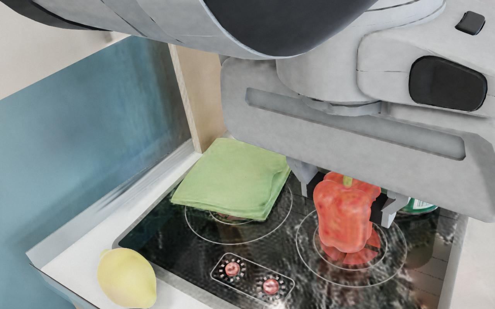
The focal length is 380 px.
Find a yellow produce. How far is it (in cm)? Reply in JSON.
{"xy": [117, 274], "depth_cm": 28.6}
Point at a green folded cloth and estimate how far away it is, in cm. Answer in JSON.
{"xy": [236, 182], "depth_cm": 37.9}
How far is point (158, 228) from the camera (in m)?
0.365
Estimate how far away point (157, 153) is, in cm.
50.9
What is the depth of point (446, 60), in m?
0.162
